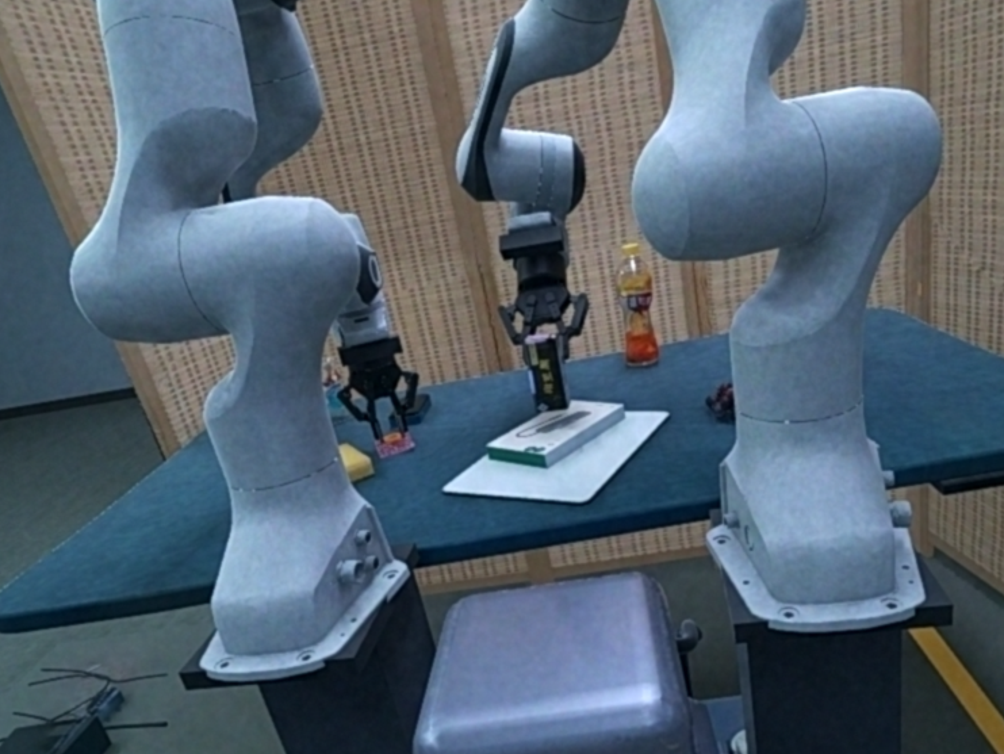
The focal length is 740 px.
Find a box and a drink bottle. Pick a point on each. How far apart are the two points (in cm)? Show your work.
Box: at (551, 367), depth ~ 103.4 cm
Drink bottle: at (639, 287), depth ~ 132.6 cm
Offset across the image ~ 23.5 cm
Depth offset = 132.6 - 103.4 = 29.2 cm
Straight-line distance = sqrt(offset across the image**2 + depth offset**2) = sqrt(23.5**2 + 29.2**2) = 37.5 cm
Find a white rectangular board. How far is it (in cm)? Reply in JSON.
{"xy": [591, 478], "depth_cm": 94.7}
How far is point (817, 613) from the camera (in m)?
0.595
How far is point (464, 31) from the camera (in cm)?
156.3
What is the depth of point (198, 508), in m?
1.101
